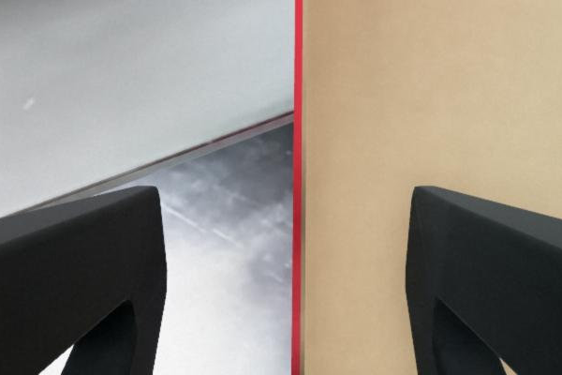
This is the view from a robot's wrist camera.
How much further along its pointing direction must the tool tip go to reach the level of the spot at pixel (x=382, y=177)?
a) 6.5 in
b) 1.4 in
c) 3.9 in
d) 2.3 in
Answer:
b)
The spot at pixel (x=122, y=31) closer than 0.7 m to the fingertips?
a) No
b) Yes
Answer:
b)
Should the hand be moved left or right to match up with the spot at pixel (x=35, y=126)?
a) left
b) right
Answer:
a)
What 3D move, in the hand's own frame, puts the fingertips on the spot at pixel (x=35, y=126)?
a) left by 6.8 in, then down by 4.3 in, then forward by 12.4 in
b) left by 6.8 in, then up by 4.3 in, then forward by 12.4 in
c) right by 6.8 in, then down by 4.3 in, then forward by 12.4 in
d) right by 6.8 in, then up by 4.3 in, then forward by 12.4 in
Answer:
a)
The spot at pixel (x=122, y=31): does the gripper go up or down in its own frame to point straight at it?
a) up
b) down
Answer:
b)
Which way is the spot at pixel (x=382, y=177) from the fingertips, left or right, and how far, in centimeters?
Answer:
right by 1.7 cm
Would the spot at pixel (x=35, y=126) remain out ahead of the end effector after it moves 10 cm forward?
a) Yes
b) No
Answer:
a)
